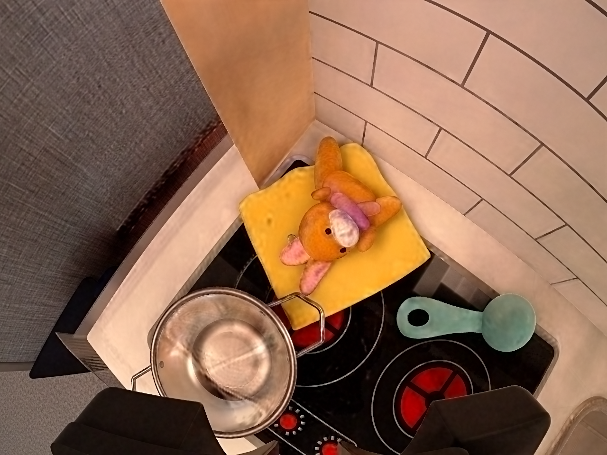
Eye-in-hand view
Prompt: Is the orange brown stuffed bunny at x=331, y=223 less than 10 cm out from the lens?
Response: no

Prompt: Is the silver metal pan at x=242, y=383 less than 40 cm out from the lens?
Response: yes

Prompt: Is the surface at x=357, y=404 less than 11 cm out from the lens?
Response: no

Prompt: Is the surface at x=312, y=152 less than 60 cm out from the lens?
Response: yes

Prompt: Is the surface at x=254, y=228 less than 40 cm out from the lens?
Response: yes

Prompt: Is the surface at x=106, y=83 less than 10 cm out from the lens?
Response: no

